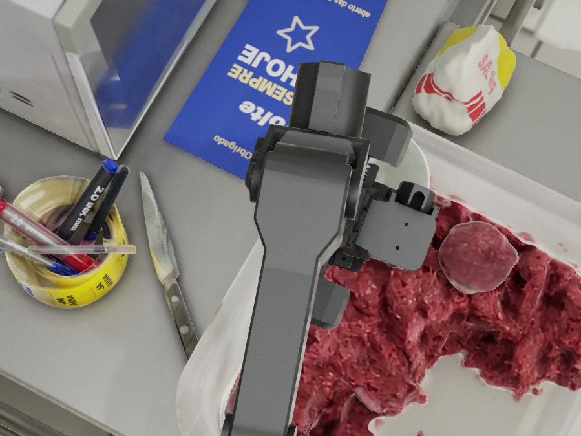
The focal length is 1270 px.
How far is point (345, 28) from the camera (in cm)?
140.1
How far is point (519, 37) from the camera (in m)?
2.377
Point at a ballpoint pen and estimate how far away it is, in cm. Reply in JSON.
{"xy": [35, 255], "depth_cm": 126.5}
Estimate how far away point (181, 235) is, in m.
1.325
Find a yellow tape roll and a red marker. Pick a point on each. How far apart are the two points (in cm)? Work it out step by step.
Yellow tape roll: at (34, 276), depth ~ 127.4 cm
Red marker: at (15, 222), depth ~ 126.1 cm
Gap in the image plane ~ 5.7 cm
Depth gap = 127.4 - 126.1 = 1.3 cm
Distance = sqrt(gap in the image plane**2 + depth gap**2) = sqrt(5.7**2 + 1.3**2) = 5.8 cm
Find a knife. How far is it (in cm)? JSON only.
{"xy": [187, 340], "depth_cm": 127.3}
